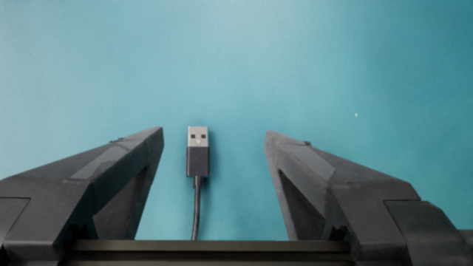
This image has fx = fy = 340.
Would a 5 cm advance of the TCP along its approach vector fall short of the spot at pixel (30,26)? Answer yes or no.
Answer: yes
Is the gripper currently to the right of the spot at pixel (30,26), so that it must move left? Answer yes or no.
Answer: yes
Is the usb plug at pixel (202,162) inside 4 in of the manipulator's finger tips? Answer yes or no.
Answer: yes
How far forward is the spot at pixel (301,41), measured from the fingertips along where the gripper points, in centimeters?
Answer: 9.7
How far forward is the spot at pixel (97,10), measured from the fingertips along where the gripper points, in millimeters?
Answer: 108
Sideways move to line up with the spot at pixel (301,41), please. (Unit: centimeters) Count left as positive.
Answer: -5.8
